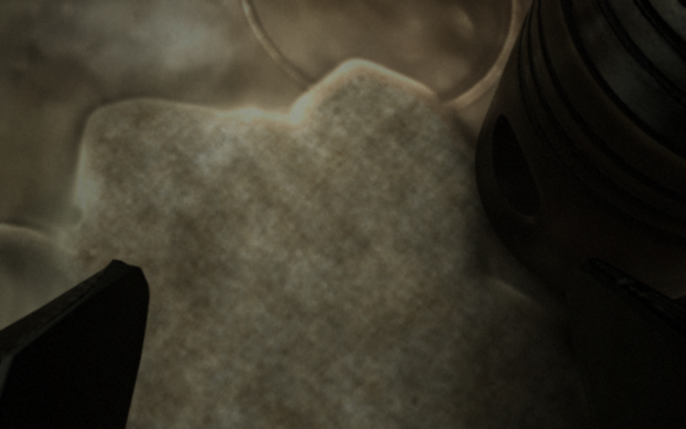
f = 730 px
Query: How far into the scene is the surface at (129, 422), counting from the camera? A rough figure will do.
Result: I'd say 10 in.
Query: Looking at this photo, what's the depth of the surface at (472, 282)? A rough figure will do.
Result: Roughly 11 in.
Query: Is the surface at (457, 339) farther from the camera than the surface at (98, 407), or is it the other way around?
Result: The surface at (457, 339).
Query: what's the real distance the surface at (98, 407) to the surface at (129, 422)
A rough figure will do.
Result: The distance is about 6 in.
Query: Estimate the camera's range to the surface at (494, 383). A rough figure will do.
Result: That's 10 in.
